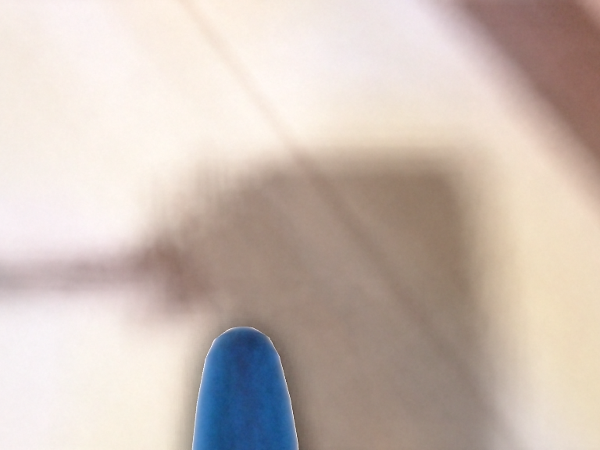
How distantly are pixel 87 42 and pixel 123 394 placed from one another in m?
0.071

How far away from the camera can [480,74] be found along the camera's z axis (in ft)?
0.587

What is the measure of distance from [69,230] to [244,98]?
4.5cm

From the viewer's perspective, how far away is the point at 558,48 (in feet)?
0.612

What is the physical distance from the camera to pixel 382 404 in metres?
0.144

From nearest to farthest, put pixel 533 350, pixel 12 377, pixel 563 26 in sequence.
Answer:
pixel 12 377 < pixel 533 350 < pixel 563 26

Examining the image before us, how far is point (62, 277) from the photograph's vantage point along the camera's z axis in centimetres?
14.1

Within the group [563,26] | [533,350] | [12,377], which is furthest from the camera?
[563,26]

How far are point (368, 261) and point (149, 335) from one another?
4.4 centimetres

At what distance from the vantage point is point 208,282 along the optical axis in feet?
0.481

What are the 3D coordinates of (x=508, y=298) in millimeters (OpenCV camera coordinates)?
(41, 14, 158)

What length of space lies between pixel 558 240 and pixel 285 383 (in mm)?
71

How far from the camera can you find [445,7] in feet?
0.606

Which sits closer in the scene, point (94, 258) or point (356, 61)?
point (94, 258)

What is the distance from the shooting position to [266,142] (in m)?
0.161

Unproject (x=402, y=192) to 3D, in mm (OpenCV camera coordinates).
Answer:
(21, -7, 163)

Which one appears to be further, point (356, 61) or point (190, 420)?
point (356, 61)

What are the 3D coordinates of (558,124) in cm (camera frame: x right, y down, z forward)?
(5.7, -2.2, 17.8)

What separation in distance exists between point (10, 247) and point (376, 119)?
0.077 m

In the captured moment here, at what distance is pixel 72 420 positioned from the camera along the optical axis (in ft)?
0.433

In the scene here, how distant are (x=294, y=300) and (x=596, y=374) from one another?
0.060 meters

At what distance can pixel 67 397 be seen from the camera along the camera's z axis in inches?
5.25

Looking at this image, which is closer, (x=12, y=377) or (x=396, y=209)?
(x=12, y=377)
